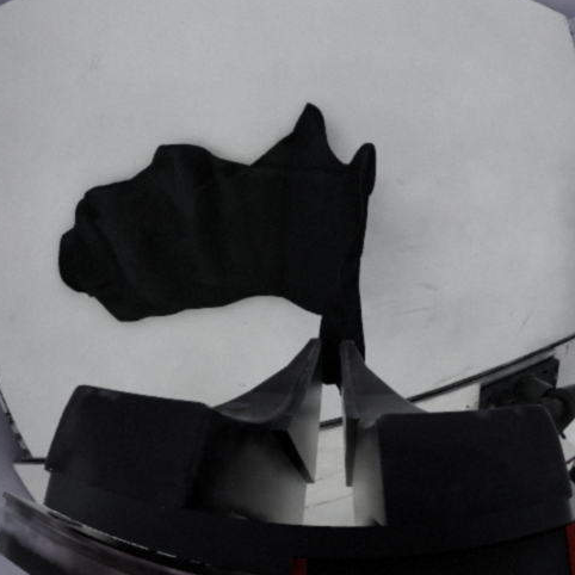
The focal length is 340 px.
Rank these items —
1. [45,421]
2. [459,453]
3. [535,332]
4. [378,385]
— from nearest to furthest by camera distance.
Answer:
[459,453] < [378,385] < [45,421] < [535,332]

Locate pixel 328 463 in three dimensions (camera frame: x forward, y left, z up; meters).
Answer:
(0.472, -0.054, -0.268)

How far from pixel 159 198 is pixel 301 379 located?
325 mm

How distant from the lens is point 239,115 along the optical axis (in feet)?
1.223

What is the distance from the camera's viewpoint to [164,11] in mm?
327

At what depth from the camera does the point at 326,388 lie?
456 mm

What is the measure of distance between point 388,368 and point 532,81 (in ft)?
1.829

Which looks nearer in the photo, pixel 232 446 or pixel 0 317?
pixel 232 446

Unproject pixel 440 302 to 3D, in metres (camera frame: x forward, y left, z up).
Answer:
(0.457, -0.220, -0.022)

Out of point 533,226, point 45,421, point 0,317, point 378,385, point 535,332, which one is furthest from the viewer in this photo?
point 535,332

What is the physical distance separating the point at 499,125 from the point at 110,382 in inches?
26.80

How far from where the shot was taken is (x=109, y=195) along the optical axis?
0.329 m

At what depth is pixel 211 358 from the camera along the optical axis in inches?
16.72

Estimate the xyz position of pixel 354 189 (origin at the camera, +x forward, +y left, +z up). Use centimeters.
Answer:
(27.0, -5.4, 8.1)

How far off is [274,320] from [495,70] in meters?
0.520

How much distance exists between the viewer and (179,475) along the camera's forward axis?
0.097 feet

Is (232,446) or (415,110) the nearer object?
(232,446)

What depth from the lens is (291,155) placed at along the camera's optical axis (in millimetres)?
385

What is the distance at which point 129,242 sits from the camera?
0.342 m

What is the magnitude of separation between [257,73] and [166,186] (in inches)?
6.96

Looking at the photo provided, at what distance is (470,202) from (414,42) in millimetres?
254

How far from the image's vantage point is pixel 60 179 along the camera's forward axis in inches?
13.94
